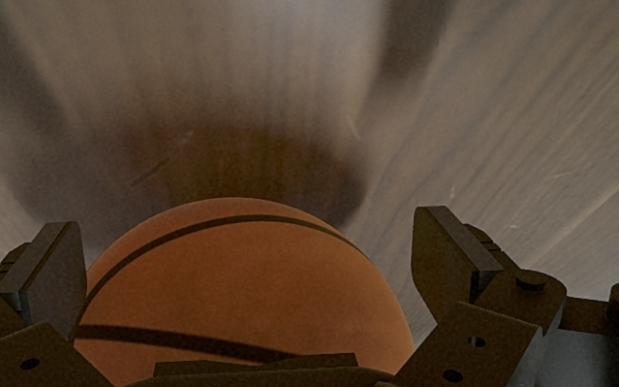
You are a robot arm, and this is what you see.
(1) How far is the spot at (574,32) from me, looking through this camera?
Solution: The depth is 14.6 centimetres.
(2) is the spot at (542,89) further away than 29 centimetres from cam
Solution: no
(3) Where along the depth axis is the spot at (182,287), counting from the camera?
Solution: I'd say 14.2 centimetres.
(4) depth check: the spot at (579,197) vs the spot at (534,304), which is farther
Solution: The spot at (579,197), by depth.
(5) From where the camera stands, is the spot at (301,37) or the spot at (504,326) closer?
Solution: It's the spot at (504,326).
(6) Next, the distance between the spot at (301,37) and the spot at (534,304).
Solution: Around 7.8 centimetres, point to point.
